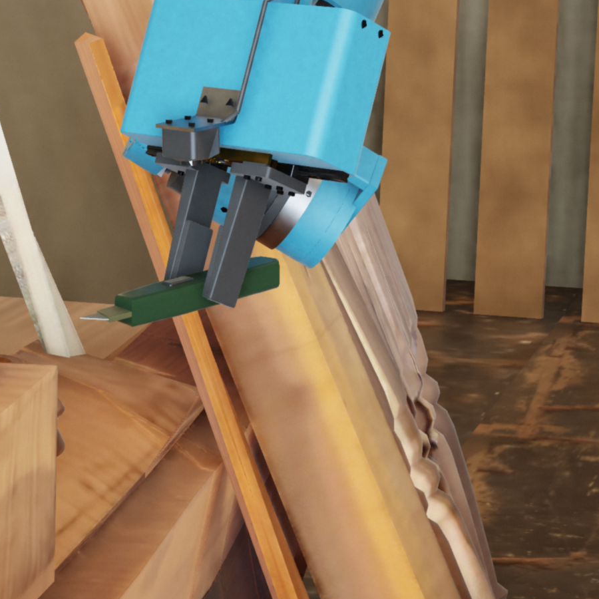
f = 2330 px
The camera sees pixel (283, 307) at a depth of 2.04 m.
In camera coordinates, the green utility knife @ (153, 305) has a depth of 1.25 m.
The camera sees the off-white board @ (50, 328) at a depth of 2.14 m.
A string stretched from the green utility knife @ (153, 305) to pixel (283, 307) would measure 0.79 m.
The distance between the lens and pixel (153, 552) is 1.74 m.
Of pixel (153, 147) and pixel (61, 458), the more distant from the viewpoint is pixel (61, 458).
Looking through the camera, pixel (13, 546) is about 1.47 m away.
